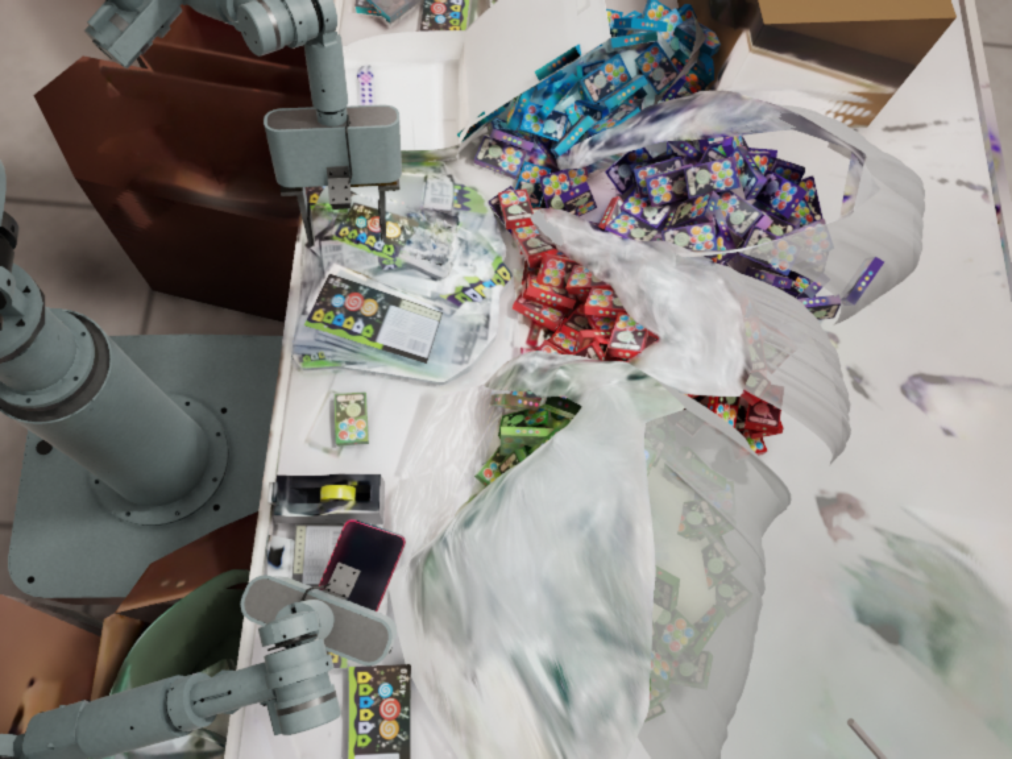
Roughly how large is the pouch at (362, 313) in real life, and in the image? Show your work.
True size ≈ 18.8 cm
Edges: (316, 299), (434, 336)
Size in pixels = √((434 − 316)² + (336 − 299)²) = 124 px
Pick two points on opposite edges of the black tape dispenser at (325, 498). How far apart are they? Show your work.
True size ≈ 15.6 cm
Edges: (267, 498), (384, 498)
Size in pixels = 384 − 267 = 117 px
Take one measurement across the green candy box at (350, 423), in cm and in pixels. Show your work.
True size ≈ 8.0 cm
Edges: (349, 392), (352, 445)
Size in pixels = √((352 − 349)² + (445 − 392)²) = 53 px
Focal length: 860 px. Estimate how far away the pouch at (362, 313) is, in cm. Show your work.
Depth = focal length × true size / size in pixels = 860 × 18.8 / 124 = 130.4 cm
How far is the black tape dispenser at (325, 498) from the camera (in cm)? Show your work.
Depth = focal length × true size / size in pixels = 860 × 15.6 / 117 = 114.7 cm
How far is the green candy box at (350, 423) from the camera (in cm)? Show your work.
Depth = focal length × true size / size in pixels = 860 × 8.0 / 53 = 129.8 cm
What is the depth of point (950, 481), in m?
1.317
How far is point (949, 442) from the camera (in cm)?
133.9
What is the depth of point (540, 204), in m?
1.419
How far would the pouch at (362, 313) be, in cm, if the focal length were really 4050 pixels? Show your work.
Depth = focal length × true size / size in pixels = 4050 × 18.8 / 124 = 614.0 cm
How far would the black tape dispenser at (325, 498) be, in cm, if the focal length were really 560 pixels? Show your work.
Depth = focal length × true size / size in pixels = 560 × 15.6 / 117 = 74.7 cm
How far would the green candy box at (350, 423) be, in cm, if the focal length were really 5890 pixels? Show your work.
Depth = focal length × true size / size in pixels = 5890 × 8.0 / 53 = 889.1 cm
